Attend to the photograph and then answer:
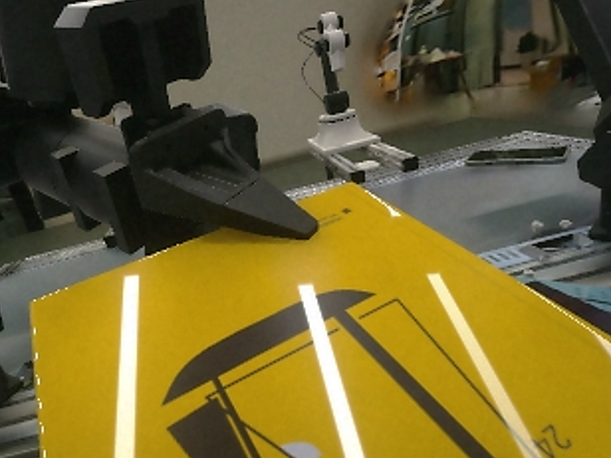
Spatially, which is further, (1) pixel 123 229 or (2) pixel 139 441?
(1) pixel 123 229

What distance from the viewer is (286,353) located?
0.114m

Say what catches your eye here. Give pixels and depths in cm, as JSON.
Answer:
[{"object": "smartphone", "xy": [494, 159], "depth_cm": 80.2}]

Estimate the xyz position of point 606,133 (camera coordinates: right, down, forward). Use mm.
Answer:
(289, -95, 444)

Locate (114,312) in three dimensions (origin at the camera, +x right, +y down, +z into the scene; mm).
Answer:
(-66, 28, 124)

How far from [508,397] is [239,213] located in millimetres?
102

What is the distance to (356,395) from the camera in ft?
0.343

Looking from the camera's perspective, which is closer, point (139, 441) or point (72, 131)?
point (139, 441)

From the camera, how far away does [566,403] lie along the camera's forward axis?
107 millimetres

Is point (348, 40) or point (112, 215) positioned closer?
point (112, 215)

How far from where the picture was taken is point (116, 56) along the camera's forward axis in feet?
0.503

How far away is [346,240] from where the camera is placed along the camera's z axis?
157 millimetres

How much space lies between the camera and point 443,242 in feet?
0.518

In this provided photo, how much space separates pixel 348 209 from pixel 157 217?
9.6cm

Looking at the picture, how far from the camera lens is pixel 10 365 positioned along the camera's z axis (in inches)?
17.19

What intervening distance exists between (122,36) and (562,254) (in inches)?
19.52

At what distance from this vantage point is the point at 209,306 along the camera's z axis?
0.127 metres

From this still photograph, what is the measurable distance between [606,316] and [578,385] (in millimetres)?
212
